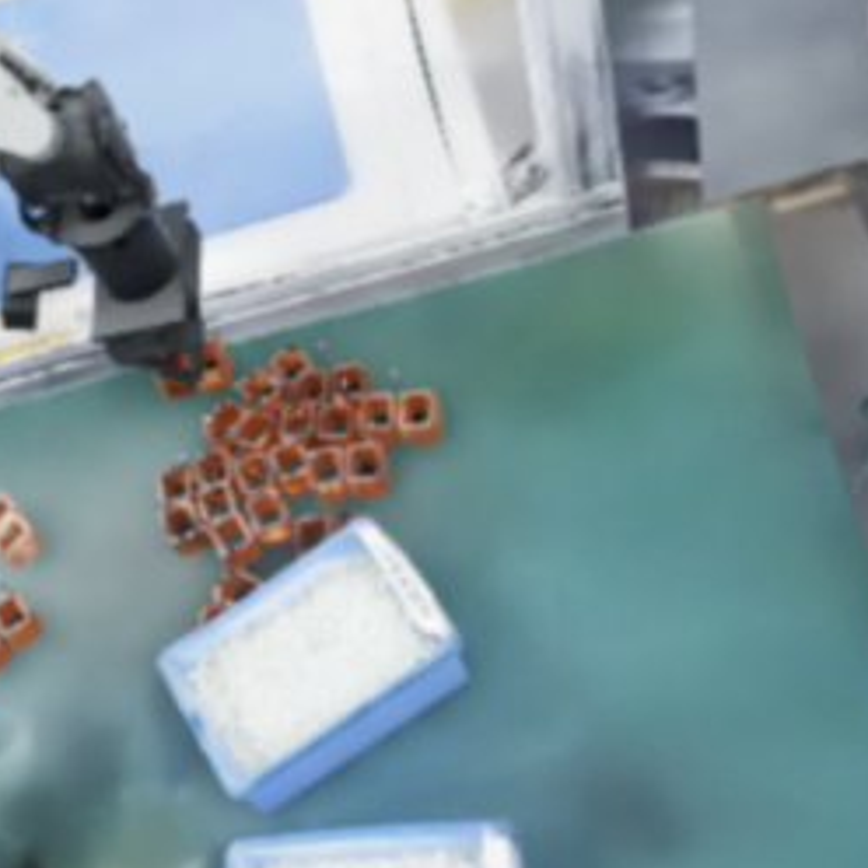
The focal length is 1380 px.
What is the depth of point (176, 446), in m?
1.006
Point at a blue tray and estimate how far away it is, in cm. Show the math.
Location: (176, 666)
Edge pixels: (199, 740), (428, 588)
Size in pixels = √((428 − 199)² + (740 − 588)²) = 275 px
True size ≈ 16.3 cm
Distance from the camera = focal length × true size / size in pixels = 1380 × 16.3 / 275 = 81.8 cm
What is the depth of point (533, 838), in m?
0.787
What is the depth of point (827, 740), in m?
0.763
